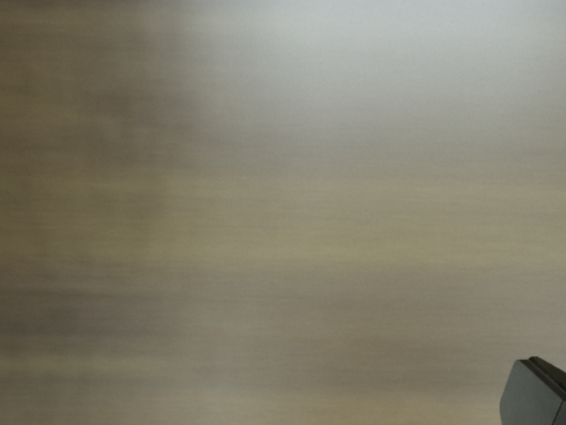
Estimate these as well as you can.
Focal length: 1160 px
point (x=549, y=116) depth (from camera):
0.445 m
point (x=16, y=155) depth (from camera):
0.440 m
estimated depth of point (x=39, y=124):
0.436 m
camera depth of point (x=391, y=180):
0.452 m
